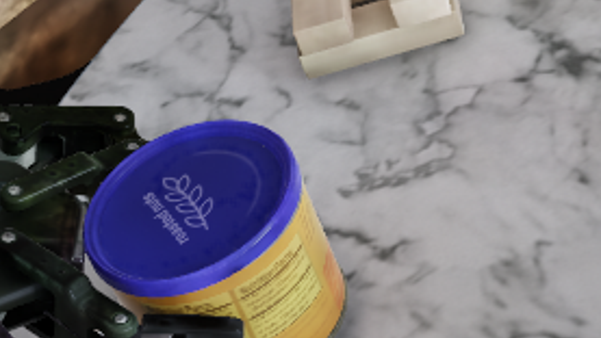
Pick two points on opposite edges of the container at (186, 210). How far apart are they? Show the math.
Actual span: about 8.6 cm
Opposite edges: (89, 259), (294, 156)
Span in the image = sqrt((294 - 89)^2 + (259 - 156)^2) = 229 px
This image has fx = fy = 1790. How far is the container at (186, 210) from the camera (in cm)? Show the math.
Depth = focal length * actual span / span in the image = 1790 * 8.6 / 229 = 67.2 cm
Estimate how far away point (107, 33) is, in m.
1.11
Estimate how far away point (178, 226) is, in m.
0.67
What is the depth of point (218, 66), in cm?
86.1
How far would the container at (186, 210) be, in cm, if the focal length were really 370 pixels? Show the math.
Depth = focal length * actual span / span in the image = 370 * 8.6 / 229 = 13.9 cm
